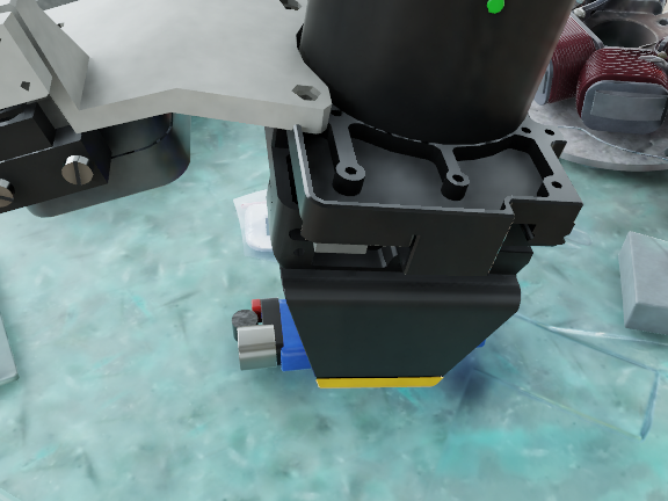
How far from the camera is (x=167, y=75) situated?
14.7 cm

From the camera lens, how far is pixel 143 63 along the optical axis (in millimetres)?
153

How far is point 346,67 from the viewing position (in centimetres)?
15.1

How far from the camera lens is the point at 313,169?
14.7 centimetres

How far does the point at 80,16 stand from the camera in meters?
0.176

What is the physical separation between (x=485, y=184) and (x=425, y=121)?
0.019m

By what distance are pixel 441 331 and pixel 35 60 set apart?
110mm

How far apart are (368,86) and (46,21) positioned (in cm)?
6.4

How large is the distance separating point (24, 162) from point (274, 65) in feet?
0.181

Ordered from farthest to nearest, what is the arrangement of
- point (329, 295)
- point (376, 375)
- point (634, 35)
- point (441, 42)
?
point (634, 35)
point (376, 375)
point (329, 295)
point (441, 42)

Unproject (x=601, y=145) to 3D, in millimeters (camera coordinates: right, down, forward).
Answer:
(117, -46, 313)

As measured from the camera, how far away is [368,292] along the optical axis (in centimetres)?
17.1

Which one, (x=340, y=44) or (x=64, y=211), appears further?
(x=64, y=211)

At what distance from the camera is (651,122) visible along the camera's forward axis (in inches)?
11.99

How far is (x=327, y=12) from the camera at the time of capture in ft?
0.494

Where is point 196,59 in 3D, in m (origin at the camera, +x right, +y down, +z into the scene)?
(-0.029, -0.040, 0.152)

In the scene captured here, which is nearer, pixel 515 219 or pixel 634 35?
pixel 515 219
